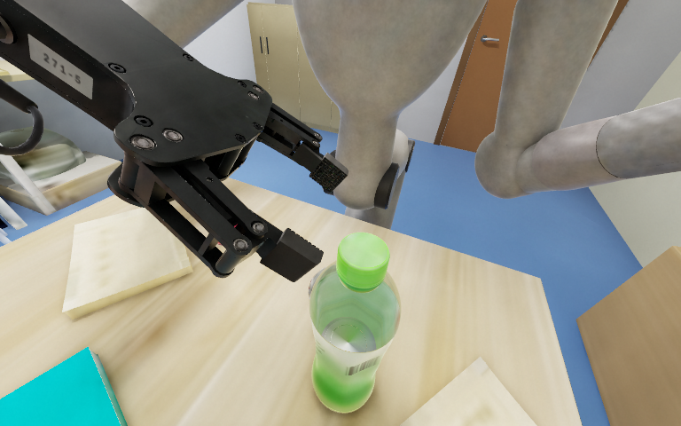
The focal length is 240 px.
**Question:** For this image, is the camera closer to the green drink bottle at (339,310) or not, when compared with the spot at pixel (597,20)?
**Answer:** Yes.

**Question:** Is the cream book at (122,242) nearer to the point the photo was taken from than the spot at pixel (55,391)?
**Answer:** No.

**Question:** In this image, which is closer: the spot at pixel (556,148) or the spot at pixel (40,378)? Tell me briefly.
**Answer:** I'd say the spot at pixel (40,378).

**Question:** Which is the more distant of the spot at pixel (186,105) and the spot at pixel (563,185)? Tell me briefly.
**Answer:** The spot at pixel (563,185), by depth.

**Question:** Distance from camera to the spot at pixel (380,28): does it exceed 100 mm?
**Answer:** Yes.

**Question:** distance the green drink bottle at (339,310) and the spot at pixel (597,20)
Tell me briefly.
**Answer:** Looks like 421 mm.

